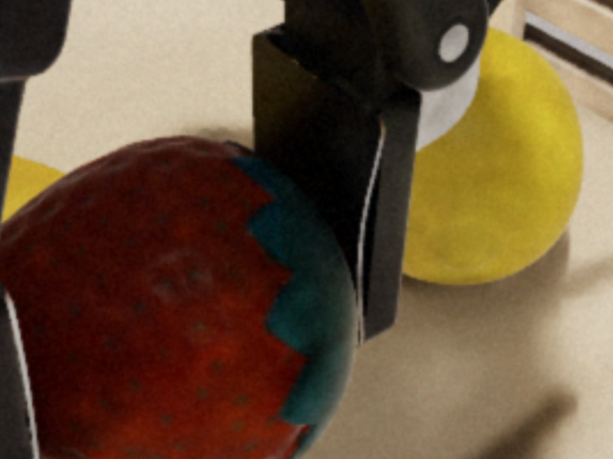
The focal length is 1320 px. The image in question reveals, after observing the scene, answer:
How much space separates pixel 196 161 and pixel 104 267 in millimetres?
17

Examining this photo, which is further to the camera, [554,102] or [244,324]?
[554,102]

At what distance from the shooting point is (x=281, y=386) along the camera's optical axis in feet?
0.449

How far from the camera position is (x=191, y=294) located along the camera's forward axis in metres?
0.133

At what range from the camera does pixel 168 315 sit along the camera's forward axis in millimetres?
133

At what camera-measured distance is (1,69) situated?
0.096 meters

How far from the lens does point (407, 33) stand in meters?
0.131

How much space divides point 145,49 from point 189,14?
0.020m

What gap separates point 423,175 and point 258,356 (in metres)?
0.130

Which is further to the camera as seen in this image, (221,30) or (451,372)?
(221,30)

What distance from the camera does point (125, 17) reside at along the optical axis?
0.370 metres

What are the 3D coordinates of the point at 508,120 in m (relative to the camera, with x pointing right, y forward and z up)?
(0.040, 0.260, 0.021)

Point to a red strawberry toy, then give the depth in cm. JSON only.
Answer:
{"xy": [171, 294], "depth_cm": 13.4}

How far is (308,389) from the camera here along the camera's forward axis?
0.139 meters

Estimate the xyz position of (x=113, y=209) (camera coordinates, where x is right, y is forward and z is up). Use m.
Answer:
(-0.020, 0.139, 0.002)

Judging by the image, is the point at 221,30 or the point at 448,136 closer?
the point at 448,136

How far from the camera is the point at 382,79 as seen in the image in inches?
5.59
